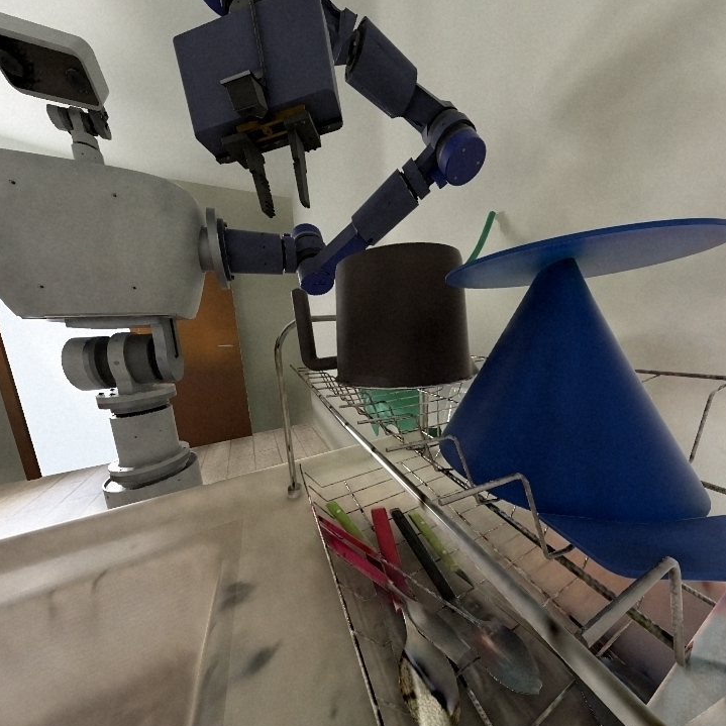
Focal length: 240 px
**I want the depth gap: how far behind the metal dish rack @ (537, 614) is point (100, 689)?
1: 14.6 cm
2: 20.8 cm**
2

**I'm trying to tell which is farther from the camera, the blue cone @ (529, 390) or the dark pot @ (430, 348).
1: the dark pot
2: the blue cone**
1

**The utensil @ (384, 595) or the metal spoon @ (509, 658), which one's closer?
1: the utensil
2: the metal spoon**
2

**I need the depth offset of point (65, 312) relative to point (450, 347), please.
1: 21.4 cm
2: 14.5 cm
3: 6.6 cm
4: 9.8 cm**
1

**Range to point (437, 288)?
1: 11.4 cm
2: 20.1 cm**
2

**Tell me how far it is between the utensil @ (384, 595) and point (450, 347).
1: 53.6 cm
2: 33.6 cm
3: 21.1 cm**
3

